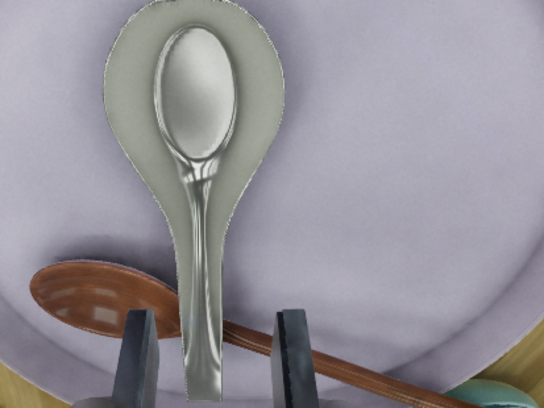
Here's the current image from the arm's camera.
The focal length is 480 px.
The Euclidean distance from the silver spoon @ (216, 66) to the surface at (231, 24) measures 1.6cm.
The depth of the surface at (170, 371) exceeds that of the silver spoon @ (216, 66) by 8.3cm.
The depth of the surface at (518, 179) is 16.1cm.
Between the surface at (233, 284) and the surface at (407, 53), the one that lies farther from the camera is the surface at (233, 284).
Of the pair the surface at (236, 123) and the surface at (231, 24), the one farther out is the surface at (236, 123).
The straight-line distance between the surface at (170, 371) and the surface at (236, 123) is 13.0cm.
